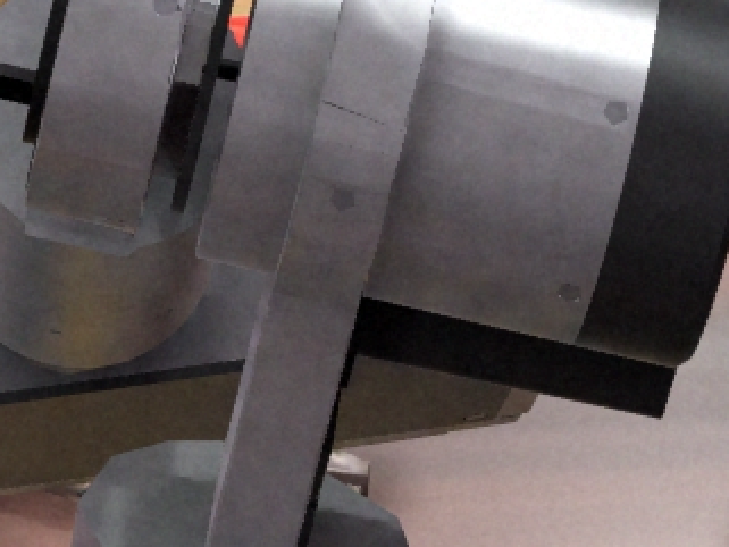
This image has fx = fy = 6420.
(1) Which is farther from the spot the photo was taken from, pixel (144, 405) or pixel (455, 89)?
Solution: pixel (144, 405)
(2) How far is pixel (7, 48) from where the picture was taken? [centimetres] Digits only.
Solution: 94.1
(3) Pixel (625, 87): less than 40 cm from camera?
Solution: No
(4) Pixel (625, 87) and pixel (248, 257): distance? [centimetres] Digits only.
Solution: 5.9
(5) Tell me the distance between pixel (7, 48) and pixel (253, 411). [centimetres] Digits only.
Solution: 7.0
